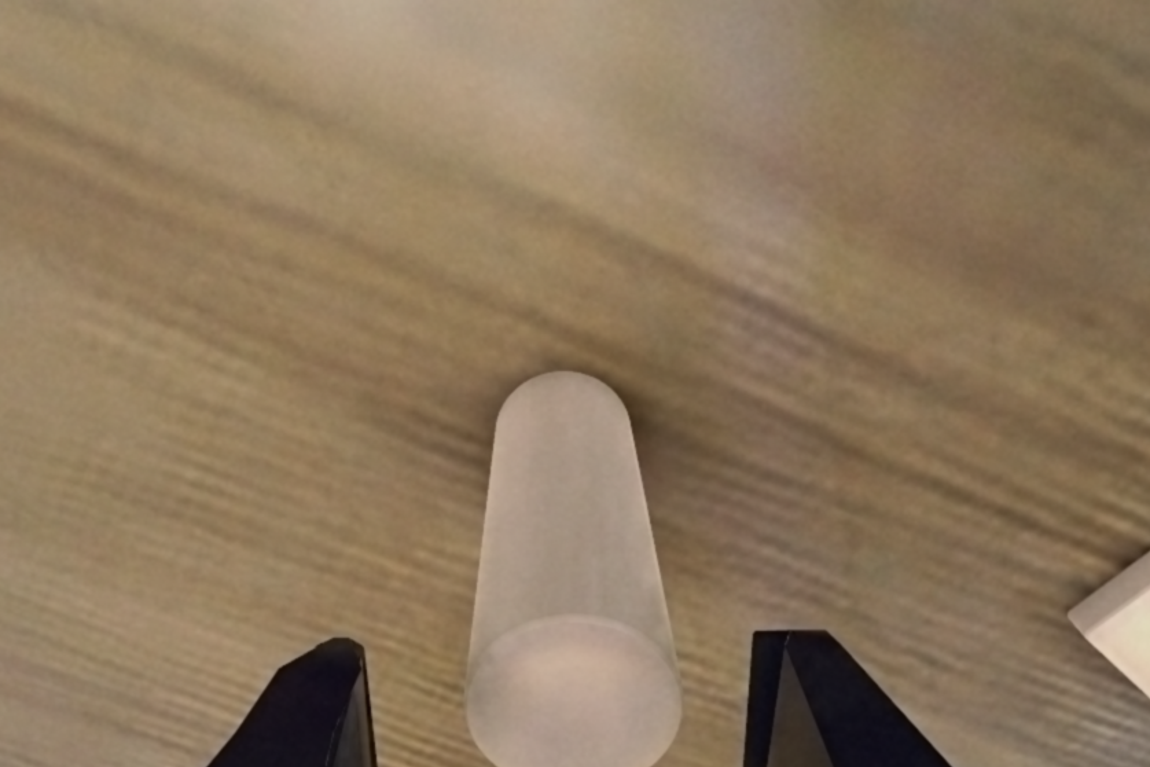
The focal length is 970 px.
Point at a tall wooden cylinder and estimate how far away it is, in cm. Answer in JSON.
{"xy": [596, 599], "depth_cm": 12.5}
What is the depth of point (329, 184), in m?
0.188
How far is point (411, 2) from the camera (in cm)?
17.4
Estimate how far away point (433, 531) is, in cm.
21.9
